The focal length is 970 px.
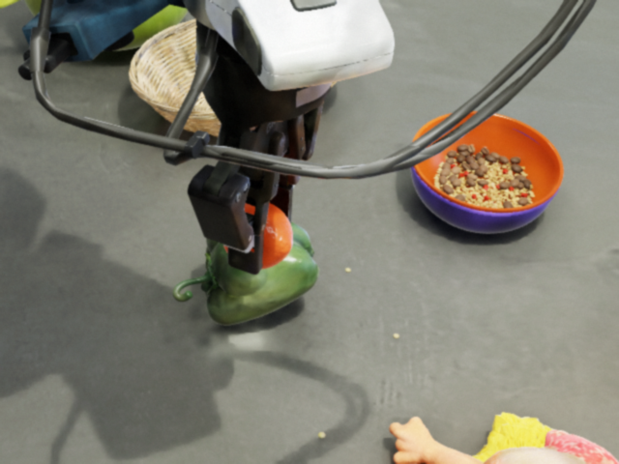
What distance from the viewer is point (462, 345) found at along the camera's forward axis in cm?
76.9

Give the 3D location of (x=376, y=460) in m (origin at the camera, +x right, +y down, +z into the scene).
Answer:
(0.048, 0.163, 0.688)

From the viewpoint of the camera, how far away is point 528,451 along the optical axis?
1.957ft

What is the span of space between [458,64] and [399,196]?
0.23 metres

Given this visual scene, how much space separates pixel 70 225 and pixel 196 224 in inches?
4.29

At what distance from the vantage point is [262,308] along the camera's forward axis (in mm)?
738

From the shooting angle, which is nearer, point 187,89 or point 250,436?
point 250,436

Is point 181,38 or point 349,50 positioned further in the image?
point 181,38

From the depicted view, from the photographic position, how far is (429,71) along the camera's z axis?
103.7 centimetres

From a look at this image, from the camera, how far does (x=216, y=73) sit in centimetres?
50.1

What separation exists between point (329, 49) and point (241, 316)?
349mm

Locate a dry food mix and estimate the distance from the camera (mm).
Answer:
[450,169], 901 mm

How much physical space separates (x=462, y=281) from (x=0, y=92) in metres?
0.49

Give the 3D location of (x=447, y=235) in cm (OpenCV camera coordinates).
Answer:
(12.2, 0.3, 85.8)

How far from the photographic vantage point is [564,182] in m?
0.92

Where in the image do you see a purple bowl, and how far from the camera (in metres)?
(452,209), 0.826 metres

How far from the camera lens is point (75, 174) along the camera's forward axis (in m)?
0.88

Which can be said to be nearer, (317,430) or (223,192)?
(223,192)

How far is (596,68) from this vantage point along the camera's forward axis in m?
1.06
